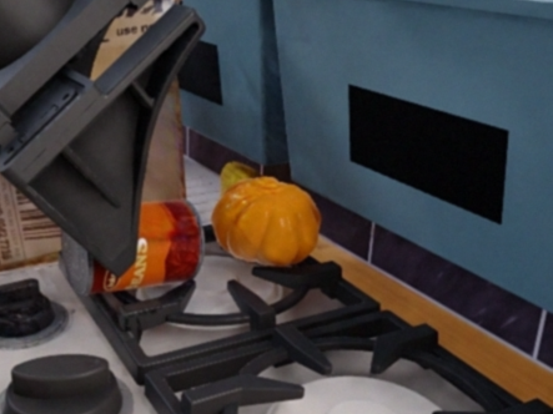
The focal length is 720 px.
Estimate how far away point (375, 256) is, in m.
0.474
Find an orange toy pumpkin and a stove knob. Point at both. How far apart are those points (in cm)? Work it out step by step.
Orange toy pumpkin: at (256, 215), depth ≈ 39.1 cm
Stove knob: at (61, 398), depth ≈ 29.7 cm
Difference across the image ≈ 11.3 cm
Depth difference = 39.1 - 29.7 = 9.4 cm
Total distance = √(difference across the image² + depth difference²) = √(11.3² + 9.4²) = 14.7 cm
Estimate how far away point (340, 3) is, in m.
0.387
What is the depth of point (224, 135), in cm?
55.6
